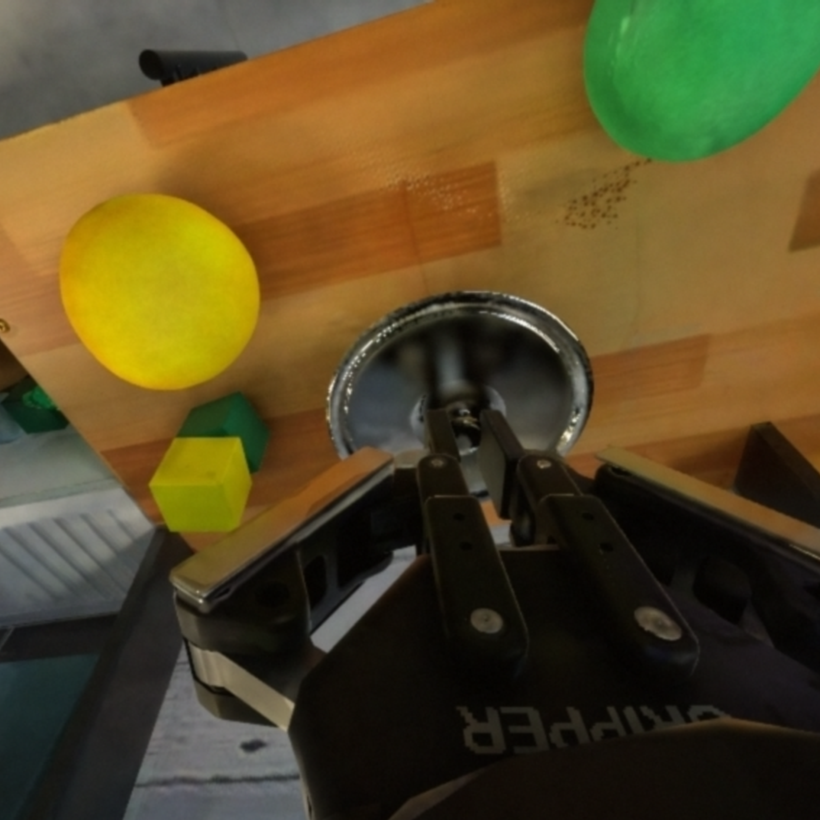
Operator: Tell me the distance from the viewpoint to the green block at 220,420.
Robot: It's roughly 20.9 cm from the lens.
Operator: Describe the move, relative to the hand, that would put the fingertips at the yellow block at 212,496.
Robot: That's 9.7 cm to the left, 3.1 cm down and 0.5 cm forward.
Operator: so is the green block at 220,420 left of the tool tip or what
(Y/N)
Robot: Y
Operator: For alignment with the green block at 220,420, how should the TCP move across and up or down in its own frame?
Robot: The alignment correction needed for the green block at 220,420 in the gripper's own frame is 10.1 cm to the left and 1.3 cm down.
